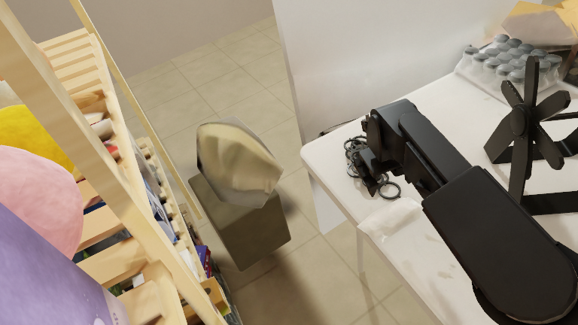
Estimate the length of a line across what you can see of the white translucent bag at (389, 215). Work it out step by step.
Real size ≈ 6.9 cm
Edges: (383, 206), (399, 230)
Size in the image = √((399 − 383)² + (230 − 206)²) = 29 px
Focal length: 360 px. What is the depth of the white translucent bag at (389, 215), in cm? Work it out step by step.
Depth = focal length × real size ÷ size in the image = 360 × 6.9 ÷ 29 = 85.7 cm
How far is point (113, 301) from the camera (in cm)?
39.7
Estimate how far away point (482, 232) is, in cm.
37.7
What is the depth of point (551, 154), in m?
0.657
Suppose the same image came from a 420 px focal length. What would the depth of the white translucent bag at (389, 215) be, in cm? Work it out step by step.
Depth = focal length × real size ÷ size in the image = 420 × 6.9 ÷ 29 = 99.9 cm
